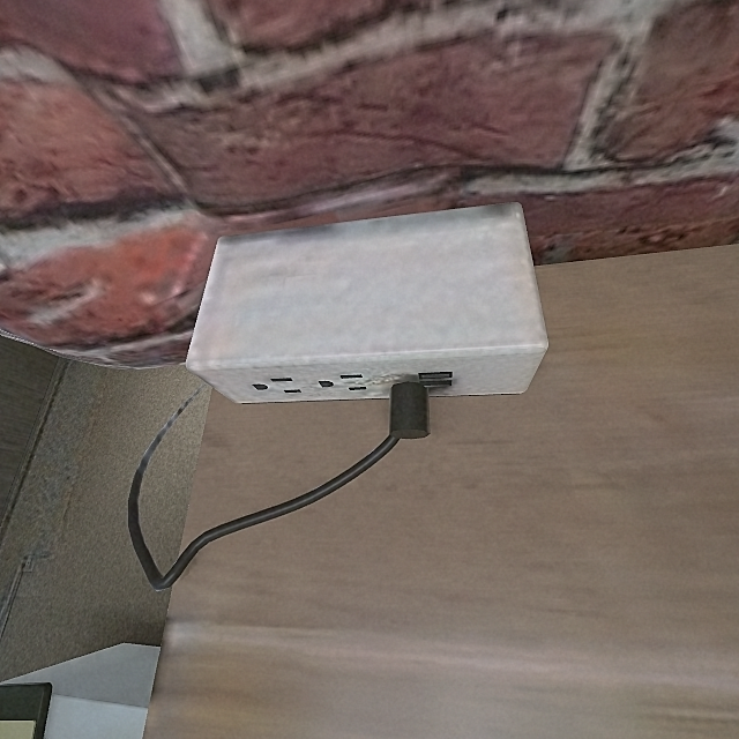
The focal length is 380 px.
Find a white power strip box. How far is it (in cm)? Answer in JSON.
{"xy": [341, 286], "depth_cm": 15.6}
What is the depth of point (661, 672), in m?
0.127
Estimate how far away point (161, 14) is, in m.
0.114
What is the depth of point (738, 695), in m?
0.122
